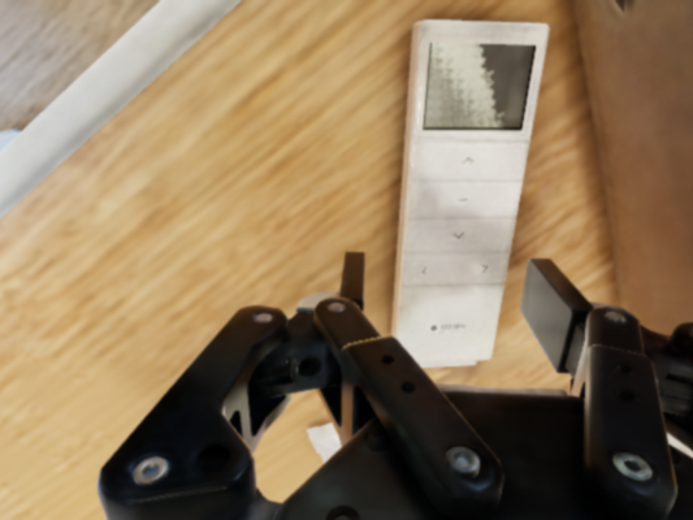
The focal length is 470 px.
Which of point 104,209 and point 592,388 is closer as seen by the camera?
point 592,388

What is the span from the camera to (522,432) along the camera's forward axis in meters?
0.086

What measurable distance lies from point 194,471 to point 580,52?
0.584 ft

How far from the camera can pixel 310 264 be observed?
0.188 metres

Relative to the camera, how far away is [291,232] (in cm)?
18.2

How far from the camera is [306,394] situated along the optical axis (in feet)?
0.705

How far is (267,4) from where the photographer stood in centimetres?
14.9

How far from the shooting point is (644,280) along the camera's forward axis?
18.3cm

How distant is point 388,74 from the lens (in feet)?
0.531

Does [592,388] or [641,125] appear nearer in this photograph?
[592,388]

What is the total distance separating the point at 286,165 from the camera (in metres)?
0.171

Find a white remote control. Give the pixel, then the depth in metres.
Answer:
(472, 235), 0.174 metres

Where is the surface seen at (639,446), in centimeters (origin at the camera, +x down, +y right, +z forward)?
(3.0, 4.6, 7.4)

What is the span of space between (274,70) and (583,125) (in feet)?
0.383

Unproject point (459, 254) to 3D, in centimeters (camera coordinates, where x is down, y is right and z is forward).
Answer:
(-0.2, 4.3, 17.6)

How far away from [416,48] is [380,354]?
10.3 cm

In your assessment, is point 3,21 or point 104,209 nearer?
point 104,209

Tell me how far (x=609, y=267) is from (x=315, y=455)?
16.3 centimetres
